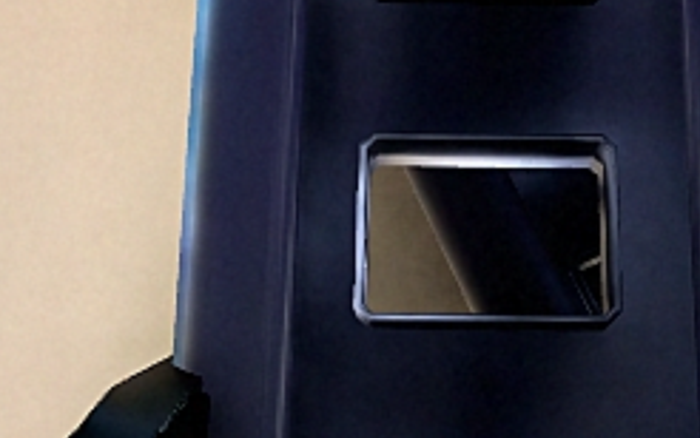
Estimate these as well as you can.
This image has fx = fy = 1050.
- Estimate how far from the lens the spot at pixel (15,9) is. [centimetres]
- 20.0 cm or so.
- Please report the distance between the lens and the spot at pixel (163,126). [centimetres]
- About 18.8 cm from the camera.
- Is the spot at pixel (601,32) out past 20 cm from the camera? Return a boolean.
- false
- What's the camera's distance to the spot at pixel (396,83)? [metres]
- That's 0.117 m.
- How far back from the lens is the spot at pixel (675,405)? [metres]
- I'd say 0.104 m.
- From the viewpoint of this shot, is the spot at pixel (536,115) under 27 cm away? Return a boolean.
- true
